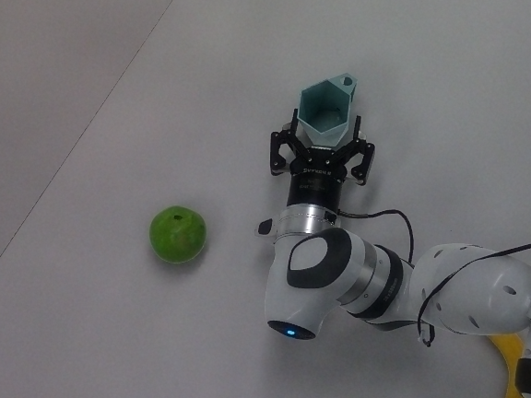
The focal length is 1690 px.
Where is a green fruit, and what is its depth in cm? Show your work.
Position in the image: (179, 229)
Edge pixels: (178, 205), (178, 263)
Span in the image = 263 - 205 = 58 px
True span: about 8.4 cm
Distance from the camera = focal length * true span / span in the image = 1690 * 8.4 / 58 = 244.8 cm
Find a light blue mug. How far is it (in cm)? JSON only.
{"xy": [332, 119], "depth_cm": 257.3}
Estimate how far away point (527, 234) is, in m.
2.512
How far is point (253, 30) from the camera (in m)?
2.631
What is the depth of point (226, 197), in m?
2.540
